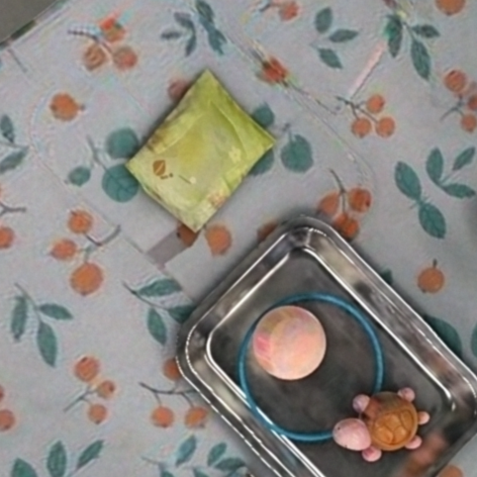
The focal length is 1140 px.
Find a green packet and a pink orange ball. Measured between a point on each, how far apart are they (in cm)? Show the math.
Green packet: at (194, 154), depth ≈ 102.9 cm
Pink orange ball: at (297, 343), depth ≈ 96.3 cm
Offset across the image ≈ 18.1 cm
Depth offset = 102.9 − 96.3 = 6.6 cm
Distance = √(offset across the image² + depth offset²) = √(18.1² + 6.6²) = 19.3 cm
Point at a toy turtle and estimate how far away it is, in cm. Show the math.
Position in the image: (393, 423)
Edge pixels: (333, 438), (418, 411)
Apparent size = √((418 − 333)² + (438 − 411)²) = 89 px
True size ≈ 8.0 cm
Depth = focal length × true size ÷ apparent size = 1140 × 8.0 ÷ 89 = 102.5 cm
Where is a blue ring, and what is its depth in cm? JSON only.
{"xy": [242, 383], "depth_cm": 101.4}
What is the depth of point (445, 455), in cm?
100.6
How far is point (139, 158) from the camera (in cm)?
102.9
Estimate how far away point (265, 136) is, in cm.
104.9
